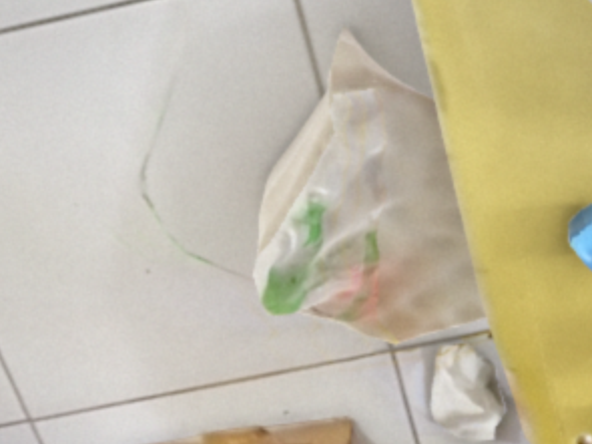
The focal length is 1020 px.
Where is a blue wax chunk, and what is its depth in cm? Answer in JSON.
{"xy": [586, 228], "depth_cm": 46.8}
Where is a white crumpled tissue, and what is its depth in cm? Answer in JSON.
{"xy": [464, 394], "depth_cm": 80.2}
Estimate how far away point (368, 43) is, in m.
0.70
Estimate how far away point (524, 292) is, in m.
0.51
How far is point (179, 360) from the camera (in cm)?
80.7
